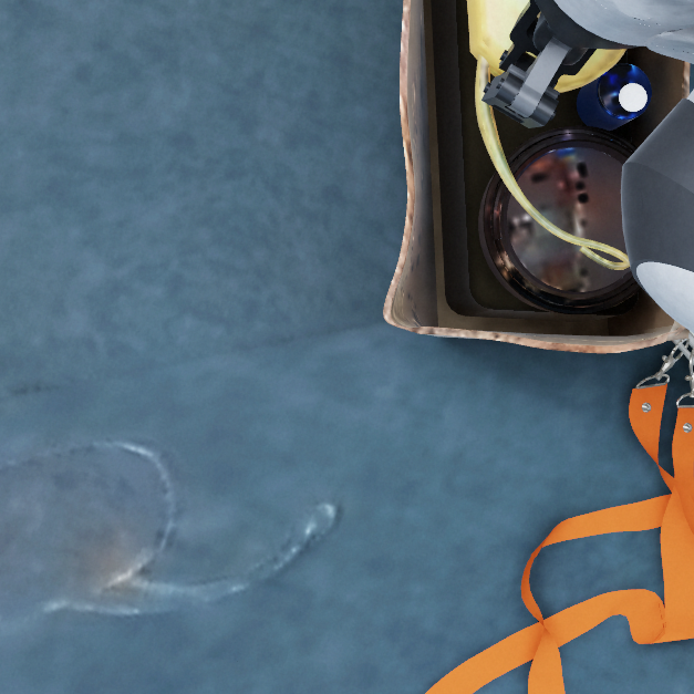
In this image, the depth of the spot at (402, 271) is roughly 1.06 m.
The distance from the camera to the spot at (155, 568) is 1.20 m.
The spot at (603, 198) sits 1.11 m from the camera.
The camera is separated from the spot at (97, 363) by 1.20 m.
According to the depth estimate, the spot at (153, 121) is 1.21 m from the camera.
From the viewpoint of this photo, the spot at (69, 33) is 1.21 m away.
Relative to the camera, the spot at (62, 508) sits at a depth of 1.20 m.
